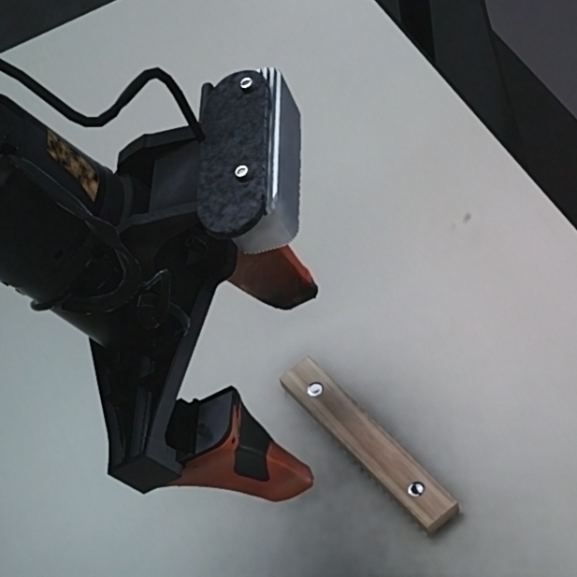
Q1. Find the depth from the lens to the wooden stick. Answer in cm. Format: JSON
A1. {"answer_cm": 69.1}

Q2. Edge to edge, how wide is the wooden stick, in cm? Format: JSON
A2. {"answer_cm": 1.9}

